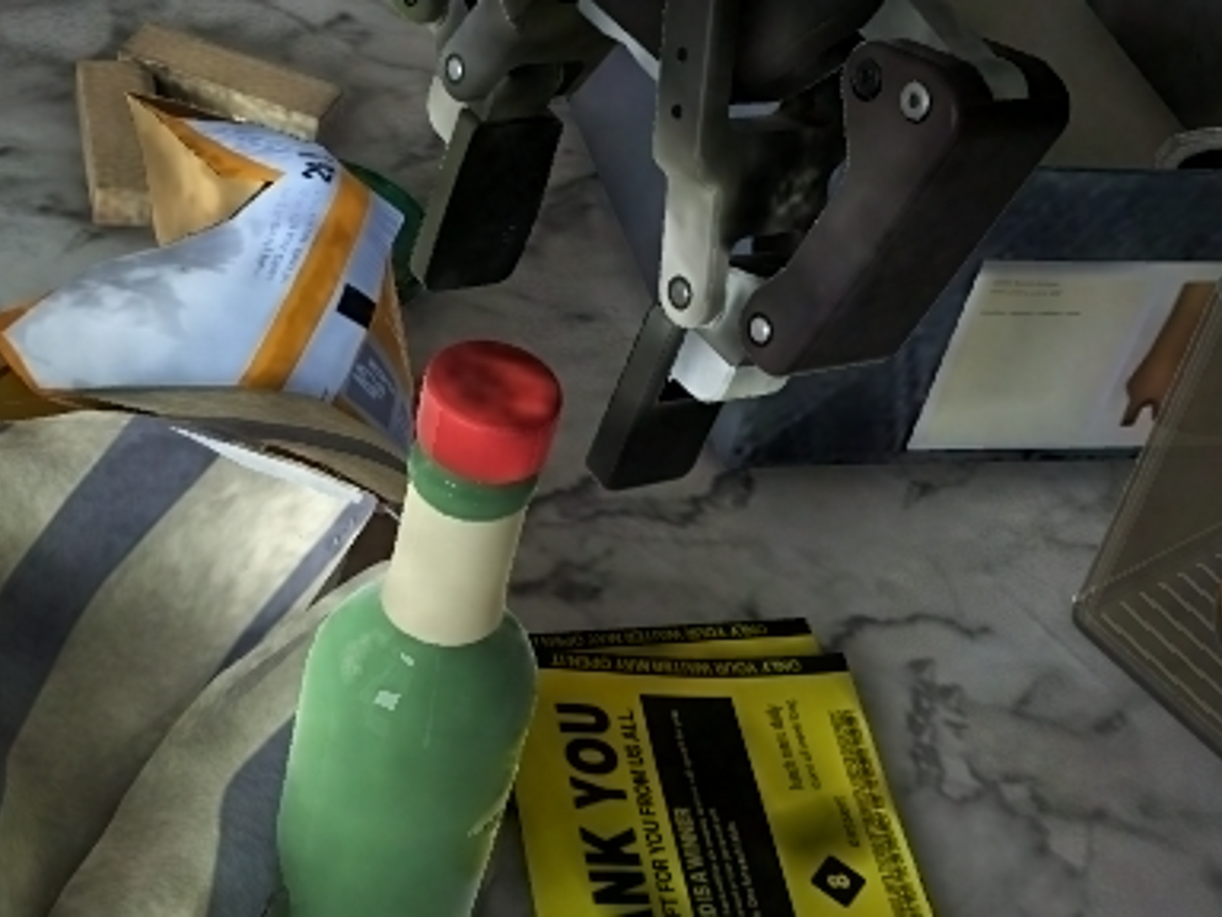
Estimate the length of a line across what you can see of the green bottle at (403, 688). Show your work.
Actual size: about 4.8 cm
Endpoints: (305, 670), (534, 713)
Size in pixels = sqrt((534 - 305)^2 + (713 - 670)^2) = 233 px
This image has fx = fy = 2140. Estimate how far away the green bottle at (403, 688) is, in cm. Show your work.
Distance = focal length * actual size / size in pixels = 2140 * 4.8 / 233 = 44.1 cm
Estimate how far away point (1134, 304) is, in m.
0.66
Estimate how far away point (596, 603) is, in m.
0.61
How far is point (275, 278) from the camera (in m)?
0.58
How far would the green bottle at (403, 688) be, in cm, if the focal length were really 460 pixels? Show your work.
Distance = focal length * actual size / size in pixels = 460 * 4.8 / 233 = 9.5 cm
